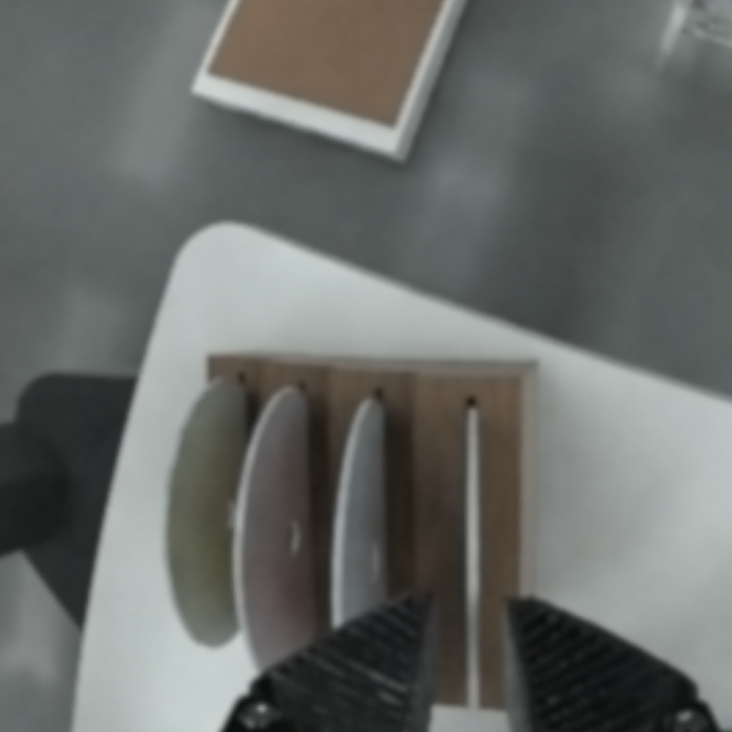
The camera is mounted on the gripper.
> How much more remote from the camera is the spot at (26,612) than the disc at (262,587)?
130.1 cm
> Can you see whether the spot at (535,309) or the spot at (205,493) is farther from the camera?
The spot at (535,309)
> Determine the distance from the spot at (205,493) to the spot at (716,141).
99.7 cm
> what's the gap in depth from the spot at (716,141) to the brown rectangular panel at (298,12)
15.8 cm
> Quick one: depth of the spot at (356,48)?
101.7 cm
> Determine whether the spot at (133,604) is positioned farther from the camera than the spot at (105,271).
Nope
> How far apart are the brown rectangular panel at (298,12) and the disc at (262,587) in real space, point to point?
111.2 cm
